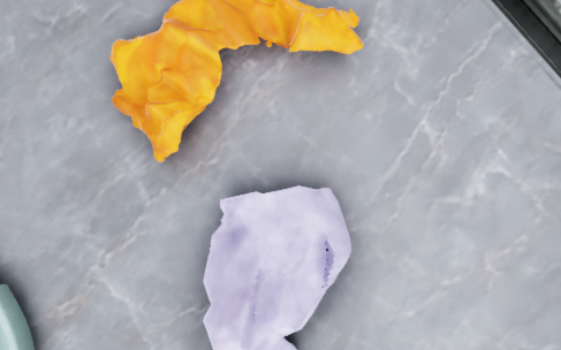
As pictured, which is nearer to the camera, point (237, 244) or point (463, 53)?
point (237, 244)

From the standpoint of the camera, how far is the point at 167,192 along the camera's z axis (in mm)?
162

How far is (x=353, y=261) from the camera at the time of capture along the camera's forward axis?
15.8cm

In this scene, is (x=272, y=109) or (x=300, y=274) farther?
(x=272, y=109)

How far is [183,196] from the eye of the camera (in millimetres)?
161

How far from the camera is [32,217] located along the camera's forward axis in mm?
160

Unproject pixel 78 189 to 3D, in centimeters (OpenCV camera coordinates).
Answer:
(-7.9, 0.6, 16.2)

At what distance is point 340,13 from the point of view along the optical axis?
0.158 meters

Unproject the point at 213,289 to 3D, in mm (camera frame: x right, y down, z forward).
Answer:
(-23, 40, 143)

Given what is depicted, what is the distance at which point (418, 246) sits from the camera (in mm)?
159

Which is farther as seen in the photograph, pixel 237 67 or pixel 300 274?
pixel 237 67

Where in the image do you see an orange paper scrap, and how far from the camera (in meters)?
(161, 93), 0.156 meters

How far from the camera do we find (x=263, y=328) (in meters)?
0.137

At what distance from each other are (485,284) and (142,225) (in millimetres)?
134

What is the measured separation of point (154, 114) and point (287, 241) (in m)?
0.067

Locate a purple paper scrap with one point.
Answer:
[263,304]

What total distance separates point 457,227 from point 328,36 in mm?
89

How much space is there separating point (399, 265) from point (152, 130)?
0.107 meters

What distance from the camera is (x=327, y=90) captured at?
169mm
